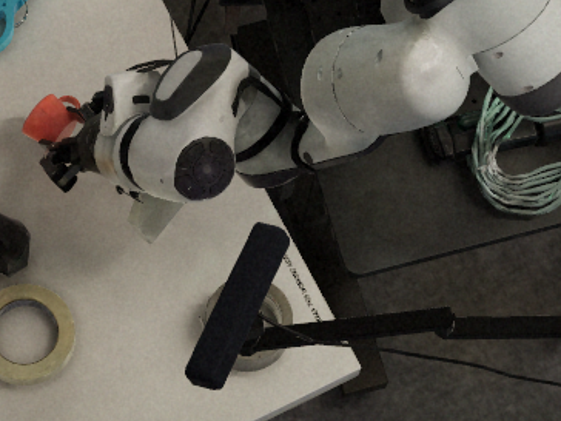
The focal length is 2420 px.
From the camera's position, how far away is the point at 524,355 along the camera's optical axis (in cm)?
363.8

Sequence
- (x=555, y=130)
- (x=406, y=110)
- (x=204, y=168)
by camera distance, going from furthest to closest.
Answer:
1. (x=555, y=130)
2. (x=204, y=168)
3. (x=406, y=110)

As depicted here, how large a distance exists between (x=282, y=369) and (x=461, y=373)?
32.51 inches

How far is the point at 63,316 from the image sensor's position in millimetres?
2822

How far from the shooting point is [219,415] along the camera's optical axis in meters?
2.820

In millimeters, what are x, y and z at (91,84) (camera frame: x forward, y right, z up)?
(2948, -230, 154)

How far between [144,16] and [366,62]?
2.258 feet

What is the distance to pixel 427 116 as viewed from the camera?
2337mm

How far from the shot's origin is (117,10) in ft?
9.788

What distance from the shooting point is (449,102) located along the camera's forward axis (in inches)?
91.98

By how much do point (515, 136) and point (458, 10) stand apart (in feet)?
2.066

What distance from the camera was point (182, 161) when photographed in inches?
99.38

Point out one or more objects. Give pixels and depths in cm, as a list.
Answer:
- red-orange cup (40,121): 281.3 cm
- beige tape roll (28,373): 279.7 cm
- blue plastic clamp (6,8): 294.9 cm
- black faceted block (2,239): 281.9 cm

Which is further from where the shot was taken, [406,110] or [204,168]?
[204,168]

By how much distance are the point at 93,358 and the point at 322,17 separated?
509 millimetres

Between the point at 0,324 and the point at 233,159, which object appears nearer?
the point at 233,159

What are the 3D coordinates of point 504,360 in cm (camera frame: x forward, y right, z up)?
(363.4, 33.7, -22.4)

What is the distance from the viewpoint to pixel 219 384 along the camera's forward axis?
2.289m
